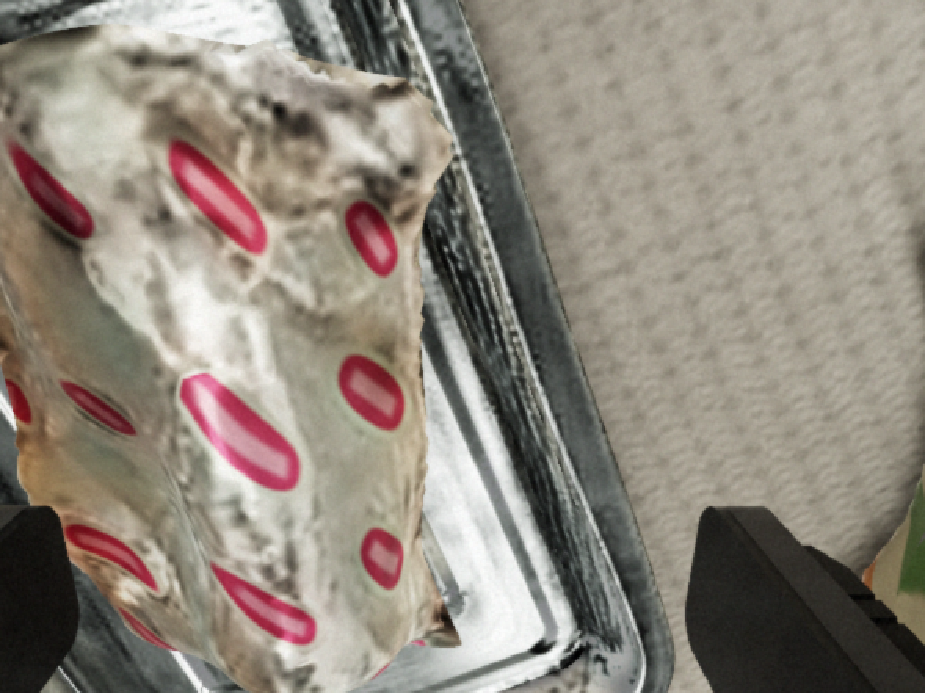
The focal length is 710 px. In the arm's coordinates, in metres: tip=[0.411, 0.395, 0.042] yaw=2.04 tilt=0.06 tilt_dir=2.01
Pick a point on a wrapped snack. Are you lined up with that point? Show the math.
Wrapped snack: pixel (220, 287)
Spot straight below the gripper: (384, 412)
Offset right in the picture ≈ -0.028 m
Offset up in the picture ≈ 0.029 m
Picture right, in the arm's axes = (cos(yaw), sin(yaw)) = (cos(2.04), sin(2.04)) = (-0.452, 0.892)
Picture up, in the arm's axes = (-sin(yaw), cos(yaw)) = (-0.892, -0.452)
Move = offset right * picture right + offset up * picture up = -0.028 * (-0.452, 0.892) + 0.029 * (-0.892, -0.452) = (-0.013, -0.038) m
Target = tip + move = (0.411, 0.395) + (-0.013, -0.038) = (0.398, 0.357) m
Length of the move = sqrt((-0.013)^2 + (-0.038)^2) = 0.040 m
Lined up (within 0.02 m)? 0.040 >= 0.02, so no
